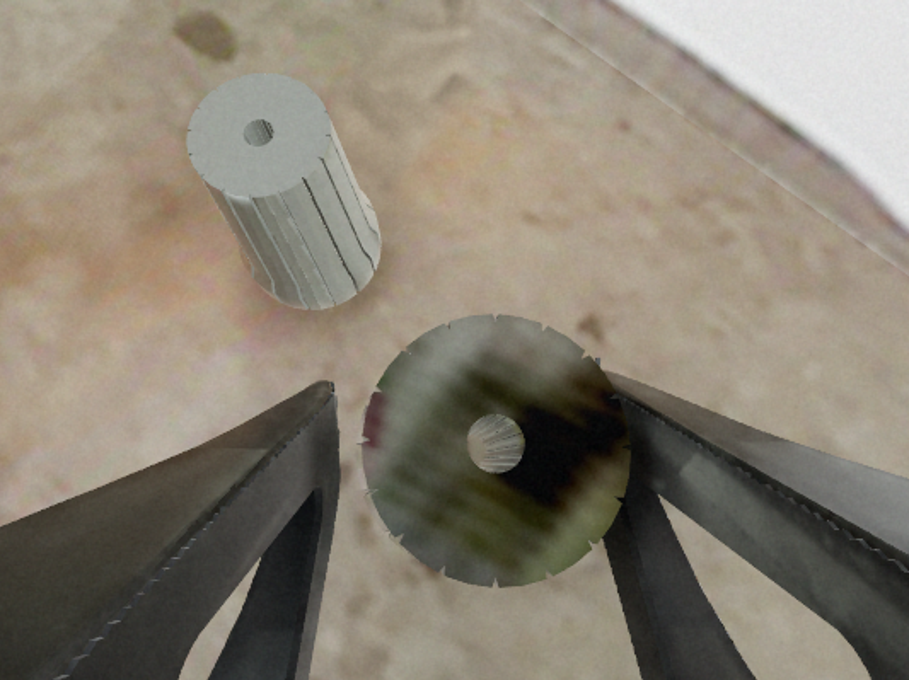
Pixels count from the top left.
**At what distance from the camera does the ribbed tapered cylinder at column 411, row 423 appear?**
The depth is 6.5cm.

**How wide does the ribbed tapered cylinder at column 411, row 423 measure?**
I'd say 3.2cm.

